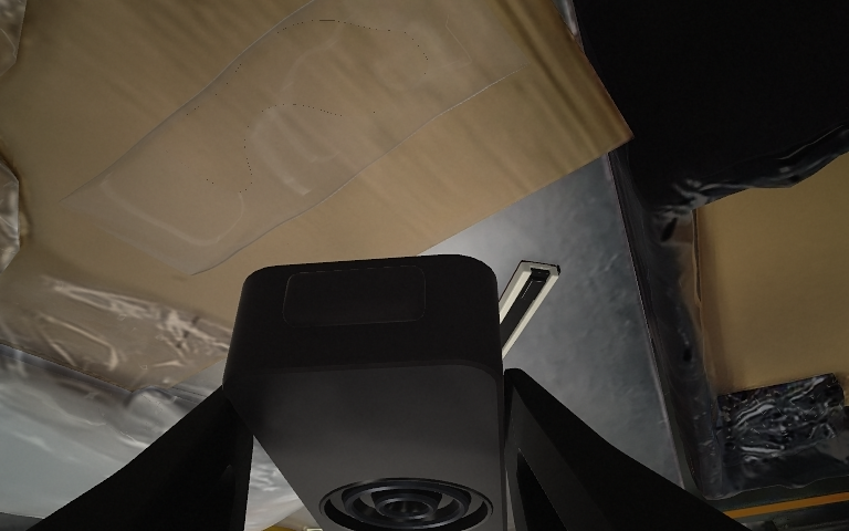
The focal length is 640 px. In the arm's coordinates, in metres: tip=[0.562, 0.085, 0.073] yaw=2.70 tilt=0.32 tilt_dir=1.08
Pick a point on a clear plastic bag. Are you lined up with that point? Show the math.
Clear plastic bag: pixel (329, 87)
Spot straight below the gripper: (377, 53)
Gap right in the picture ≈ -0.016 m
Gap up in the picture ≈ -0.011 m
Picture right, in the arm's axes = (cos(yaw), sin(yaw)) = (cos(2.70), sin(2.70)) = (-0.904, 0.427)
Picture up, in the arm's axes = (-sin(yaw), cos(yaw)) = (-0.427, -0.904)
Move = gap right * picture right + gap up * picture up = -0.016 * (-0.904, 0.427) + (-0.011) * (-0.427, -0.904) = (0.019, 0.003) m
New position = tip + move = (0.562, 0.085) + (0.019, 0.003) = (0.581, 0.088) m
Length of the move = sqrt(0.019^2 + 0.003^2) = 0.019 m
Lined up (within 0.02 m)? 0.019 < 0.02, so yes
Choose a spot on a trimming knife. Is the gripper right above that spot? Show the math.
Trimming knife: pixel (516, 304)
Spot straight below the gripper: (377, 53)
Gap right in the picture ≈ 0.065 m
Gap up in the picture ≈ -0.157 m
Picture right, in the arm's axes = (cos(yaw), sin(yaw)) = (cos(2.70), sin(2.70)) = (-0.904, 0.427)
Picture up, in the arm's axes = (-sin(yaw), cos(yaw)) = (-0.427, -0.904)
Move = gap right * picture right + gap up * picture up = 0.065 * (-0.904, 0.427) + (-0.157) * (-0.427, -0.904) = (0.008, 0.170) m
New position = tip + move = (0.562, 0.085) + (0.008, 0.170) = (0.570, 0.255) m
Length of the move = sqrt(0.008^2 + 0.170^2) = 0.170 m
Lined up (within 0.02 m)? 0.170 >= 0.02, so no
